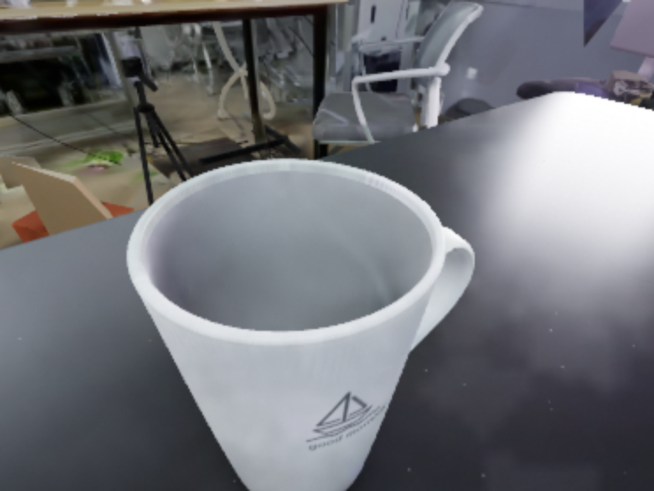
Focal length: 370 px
the white mug seen at [268, 324] lateral offset from jaws (inches; positive means right) = -0.9
the surface at [415, 395] lateral offset from jaws (inches; positive means right) = +2.2
the white mug seen at [268, 324] depth value (inches) = 7.0
